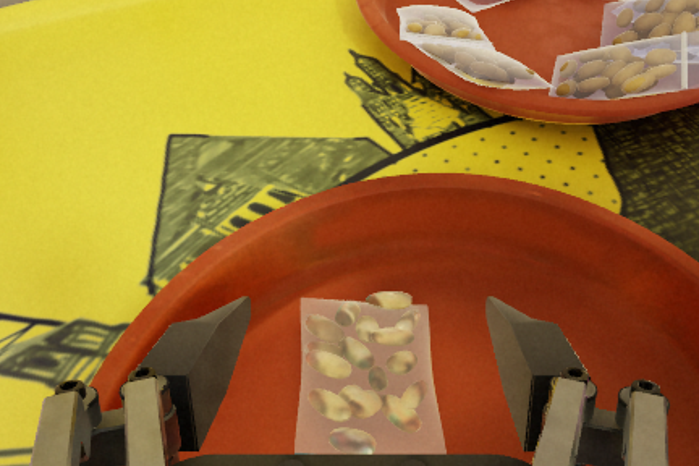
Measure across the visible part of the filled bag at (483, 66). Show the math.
Physical size ≈ 6.7 cm
Edges: (422, 51), (548, 83)
Apparent size = √((548 - 422)² + (83 - 51)²) = 130 px
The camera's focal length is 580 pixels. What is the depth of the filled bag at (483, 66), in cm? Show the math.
Distance from the camera = focal length × physical size / apparent size = 580 × 6.7 / 130 = 29.9 cm
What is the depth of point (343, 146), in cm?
30.3
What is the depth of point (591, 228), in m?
0.237
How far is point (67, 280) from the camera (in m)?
0.254
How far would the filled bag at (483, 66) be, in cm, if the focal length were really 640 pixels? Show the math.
Distance from the camera = focal length × physical size / apparent size = 640 × 6.7 / 130 = 33.0 cm
